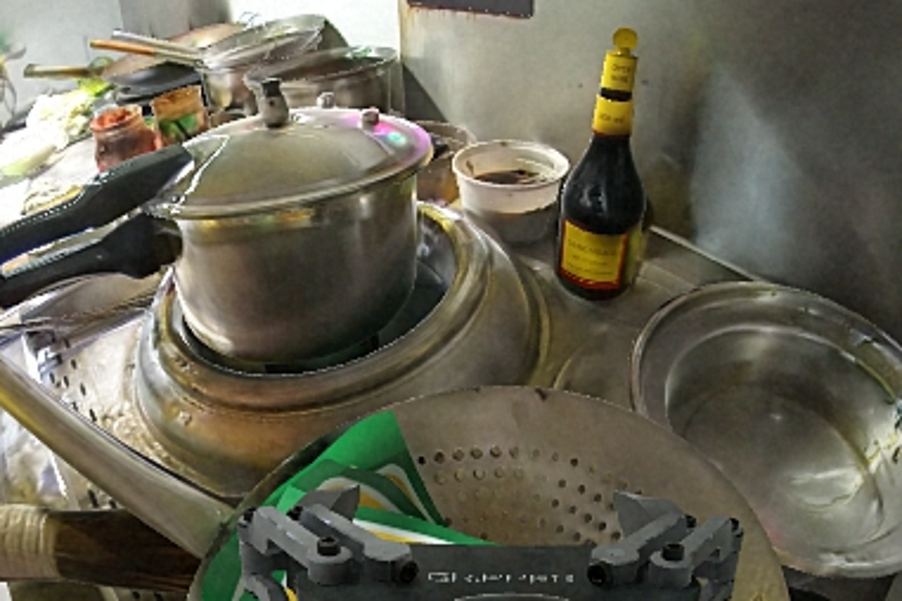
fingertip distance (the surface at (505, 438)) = 4.6 inches
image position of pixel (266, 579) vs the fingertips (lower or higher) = lower
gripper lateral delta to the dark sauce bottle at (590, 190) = right by 4.4 inches
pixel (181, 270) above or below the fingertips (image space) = above
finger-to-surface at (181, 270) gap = 13.6 inches
